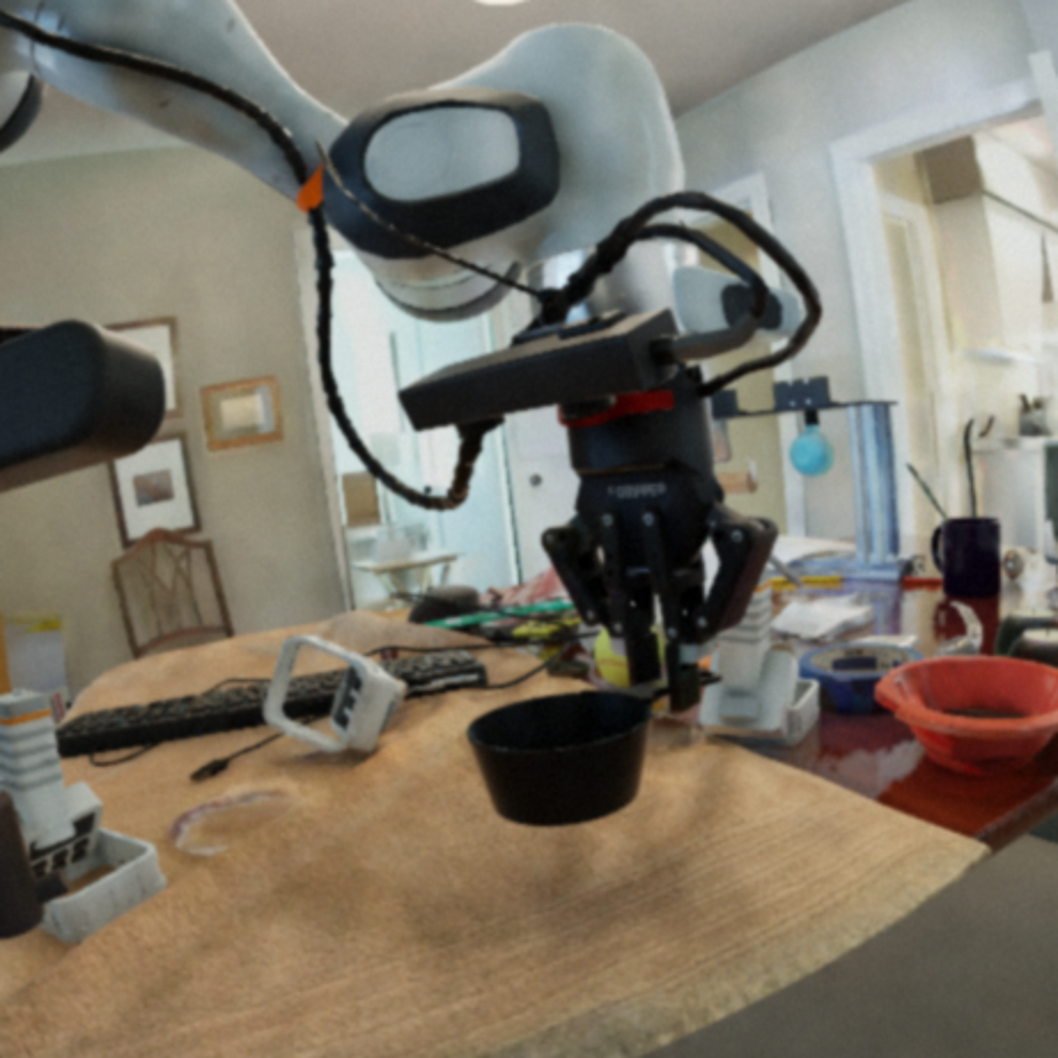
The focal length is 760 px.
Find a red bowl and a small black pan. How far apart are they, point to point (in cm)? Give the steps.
Red bowl: at (971, 691), depth ≈ 48.6 cm
Small black pan: at (597, 760), depth ≈ 31.0 cm
Difference in the image plane ≈ 28.7 cm
Depth difference = 48.6 - 31.0 = 17.6 cm
Distance = sqrt(difference in the image plane^2 + depth difference^2) = sqrt(28.7^2 + 17.6^2) = 33.7 cm
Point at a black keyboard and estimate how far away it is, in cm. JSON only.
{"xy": [230, 710], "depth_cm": 66.1}
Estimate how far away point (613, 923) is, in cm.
32.2
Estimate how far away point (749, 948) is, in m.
0.291
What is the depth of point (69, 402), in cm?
13.8
